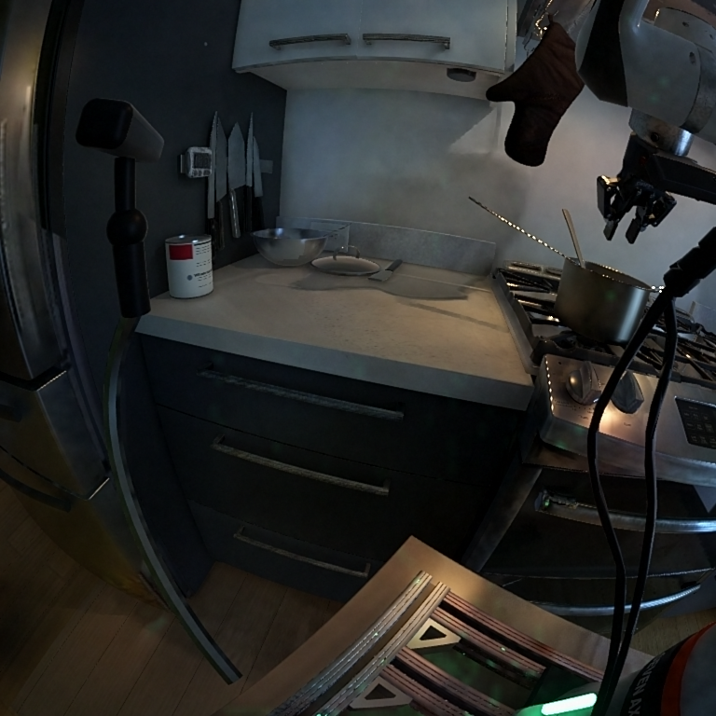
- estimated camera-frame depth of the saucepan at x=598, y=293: 45 cm.
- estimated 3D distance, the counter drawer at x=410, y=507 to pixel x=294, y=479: 22 cm.
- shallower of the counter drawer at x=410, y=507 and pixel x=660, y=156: Pixel x=660, y=156.
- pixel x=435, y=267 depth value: 99 cm.
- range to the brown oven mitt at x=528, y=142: 50 cm.
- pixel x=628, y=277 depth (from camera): 52 cm.
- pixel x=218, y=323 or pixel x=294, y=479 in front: Pixel x=218, y=323.
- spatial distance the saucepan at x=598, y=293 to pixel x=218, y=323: 59 cm.
